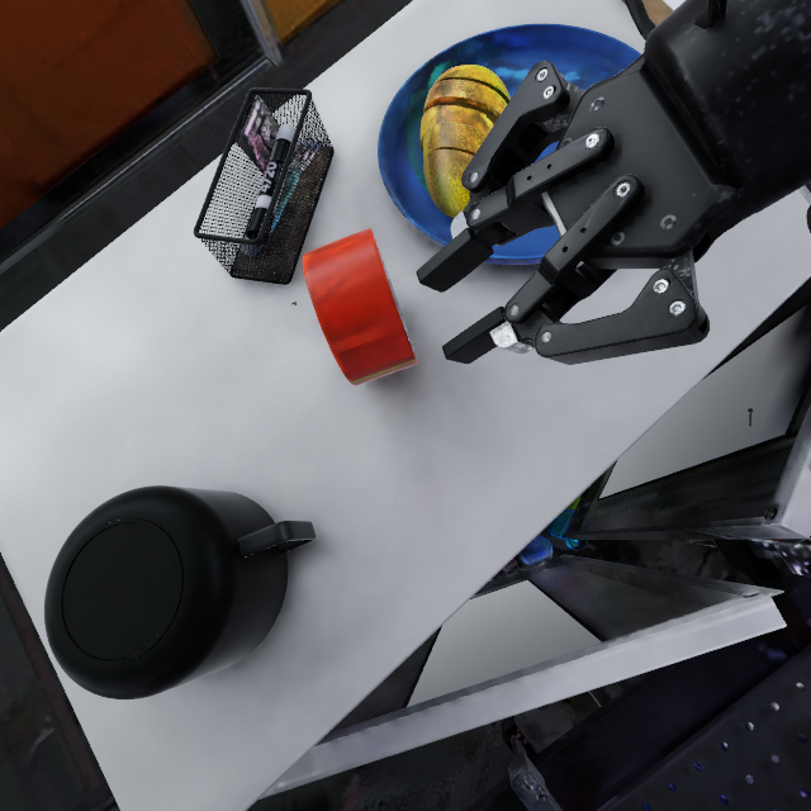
1. Grasp planning: width of the black mug at pixel (166,569)? Reply in plain English.
About 5 in, judging by the image.
2. narrower than 2 in, the black wire mesh holder at pixel (198,224)? Write 1 for yes and 0 for no.
0
3. Find the depth of the red tape roll. Reply in plain English.
Approximately 11 in.
4. Looking at this picture, how long is the black wire mesh holder at pixel (198,224)? Reply in plain English.
7 in, roughly.
5. how far away is the red tape roll at pixel (364,308) from the black mug at pixel (166,569)
Reply in plain English.
About 7 in, straight-line.
